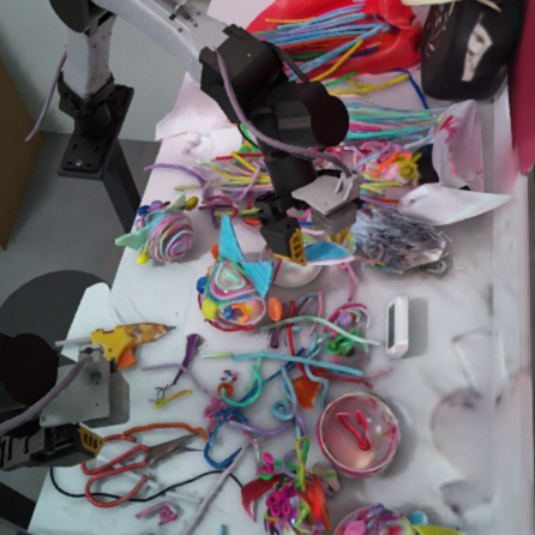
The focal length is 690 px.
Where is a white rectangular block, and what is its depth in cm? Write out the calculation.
Position in the image: (398, 322)
Endpoints: (397, 294), (397, 357)
Span in the image = 357 - 294 = 63 px
Actual span ≈ 8.9 cm
Depth = focal length * actual span / span in the image = 690 * 8.9 / 63 = 97.5 cm
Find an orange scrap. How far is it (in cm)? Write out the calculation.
Position in the image: (302, 390)
Endpoints: (293, 388), (316, 396)
Span in the image = sqrt((316 - 293)^2 + (396 - 388)^2) = 24 px
Actual span ≈ 3.2 cm
Depth = focal length * actual span / span in the image = 690 * 3.2 / 24 = 92.0 cm
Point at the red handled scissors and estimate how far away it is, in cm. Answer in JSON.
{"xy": [161, 451], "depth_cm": 91.1}
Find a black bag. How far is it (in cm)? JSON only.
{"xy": [470, 55], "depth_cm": 109.8}
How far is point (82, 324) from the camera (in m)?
1.037
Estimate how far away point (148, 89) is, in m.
1.991
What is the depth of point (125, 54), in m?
1.887
